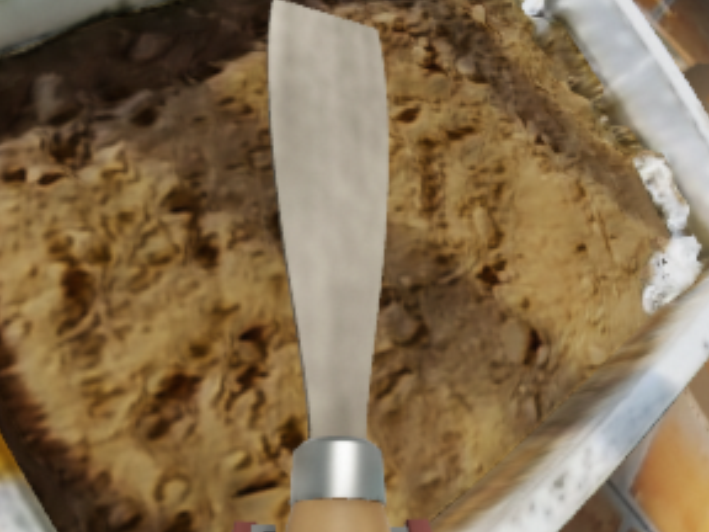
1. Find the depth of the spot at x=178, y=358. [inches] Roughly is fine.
9 inches
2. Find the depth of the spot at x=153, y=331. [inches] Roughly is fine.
9 inches
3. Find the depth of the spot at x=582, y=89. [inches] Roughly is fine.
15 inches
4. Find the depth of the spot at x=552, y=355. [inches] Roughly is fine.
11 inches
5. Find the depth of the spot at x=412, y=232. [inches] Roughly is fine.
11 inches
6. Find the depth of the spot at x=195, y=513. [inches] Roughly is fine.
8 inches
